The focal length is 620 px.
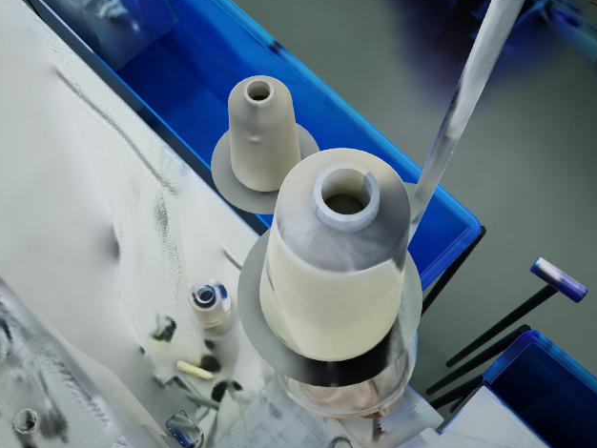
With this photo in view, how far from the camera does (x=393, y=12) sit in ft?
6.681

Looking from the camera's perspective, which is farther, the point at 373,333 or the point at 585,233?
the point at 585,233

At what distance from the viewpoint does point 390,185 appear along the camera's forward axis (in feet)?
1.319

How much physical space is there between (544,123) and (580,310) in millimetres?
582

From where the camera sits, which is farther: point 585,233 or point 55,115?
point 585,233

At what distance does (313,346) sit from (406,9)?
1754mm

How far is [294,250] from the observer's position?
394 millimetres

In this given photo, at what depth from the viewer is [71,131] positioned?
997 millimetres

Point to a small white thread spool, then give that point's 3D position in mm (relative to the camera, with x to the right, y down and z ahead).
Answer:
(219, 305), at (-101, 105, 793)

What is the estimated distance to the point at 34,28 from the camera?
1075mm

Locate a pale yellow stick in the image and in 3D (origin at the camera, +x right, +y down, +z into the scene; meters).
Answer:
[195,372], at (-0.140, 0.202, 0.842)

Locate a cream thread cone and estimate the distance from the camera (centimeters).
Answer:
[266, 118], 52.4 centimeters

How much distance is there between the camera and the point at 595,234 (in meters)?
1.740

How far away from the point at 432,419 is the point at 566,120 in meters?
1.361

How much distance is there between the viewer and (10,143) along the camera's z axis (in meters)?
0.988

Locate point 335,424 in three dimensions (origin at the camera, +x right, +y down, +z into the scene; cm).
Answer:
(4.9, 26.8, 82.3)

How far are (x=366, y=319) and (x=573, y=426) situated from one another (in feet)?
2.213

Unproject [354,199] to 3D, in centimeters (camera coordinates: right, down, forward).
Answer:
(3.8, -1.7, 42.1)

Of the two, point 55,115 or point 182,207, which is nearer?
point 182,207

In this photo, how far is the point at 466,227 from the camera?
0.967 meters
